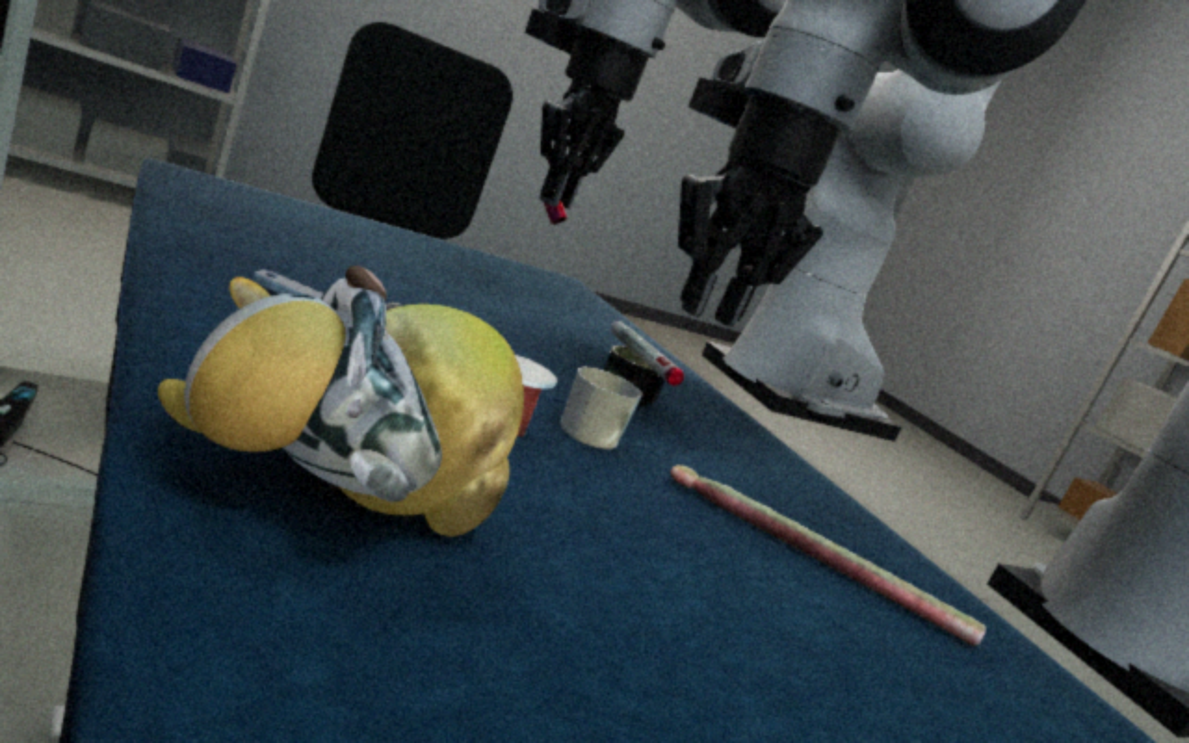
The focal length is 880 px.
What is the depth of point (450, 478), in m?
0.43
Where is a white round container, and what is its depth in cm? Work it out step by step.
Position in the image: (595, 392)
Edges: (568, 398), (629, 419)
Span in the image = √((629 - 568)² + (419 - 398)²) = 65 px
Physical span ≈ 5.0 cm
Depth = focal length · physical span / span in the image = 880 · 5.0 / 65 = 67.7 cm
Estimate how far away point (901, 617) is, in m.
0.59
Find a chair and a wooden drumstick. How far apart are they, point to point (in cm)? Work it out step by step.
Chair: at (431, 140), depth ≈ 222.7 cm
Wooden drumstick: at (918, 599), depth ≈ 59.4 cm
Offset across the image ≈ 97.6 cm
Depth offset = 222.7 - 59.4 = 163.3 cm
Straight-line distance = √(offset across the image² + depth offset²) = √(97.6² + 163.3²) = 190.2 cm
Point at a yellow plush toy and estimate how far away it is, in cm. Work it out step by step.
Position in the image: (430, 444)
Edges: (218, 325), (510, 450)
Span in the image = √((510 - 218)² + (450 - 325)²) = 318 px
Physical span ≈ 15.0 cm
Depth = focal length · physical span / span in the image = 880 · 15.0 / 318 = 41.5 cm
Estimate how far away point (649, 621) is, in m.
0.46
